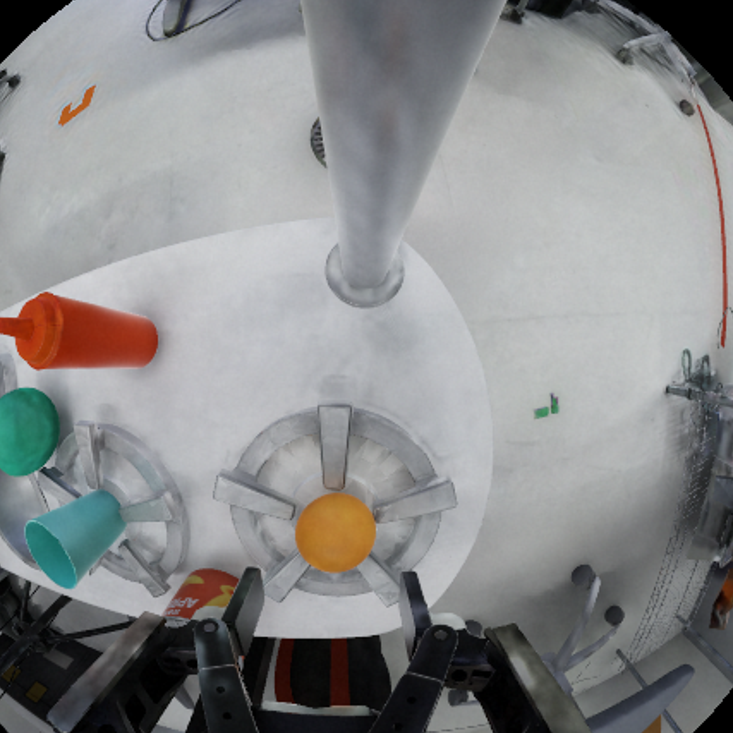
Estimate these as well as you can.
Need depth of the office chair @ (x=582, y=574) from the camera. Answer in centimetres. No need to be exact. Tell me briefly.

65 centimeters.

Need depth of the green ball @ (x=35, y=416) from the camera. Answer in centimetres. No need to be exact. Tell me briefly.

14 centimeters.

Need depth of the orange ball @ (x=323, y=526) from the camera. Answer in centimetres. No need to be exact. Tell me briefly.

14 centimeters.

Need depth of the red bottle @ (x=78, y=342) from the camera. Answer in centimetres. No need to be exact. Tell me briefly.

11 centimeters.

Need depth of point (x=409, y=557) from the camera. Answer in centimetres. No need to be exact. Tell me briefly.

19 centimeters.

